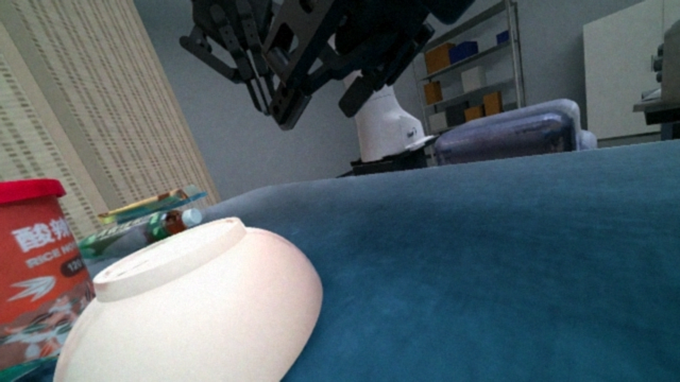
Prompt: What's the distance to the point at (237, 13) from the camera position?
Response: Roughly 22.5 centimetres

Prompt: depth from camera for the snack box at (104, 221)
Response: Roughly 41.7 centimetres

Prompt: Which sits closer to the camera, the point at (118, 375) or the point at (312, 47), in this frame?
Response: The point at (118, 375)

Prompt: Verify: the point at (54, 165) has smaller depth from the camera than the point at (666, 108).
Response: No

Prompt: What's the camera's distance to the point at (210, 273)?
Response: Roughly 9.0 centimetres

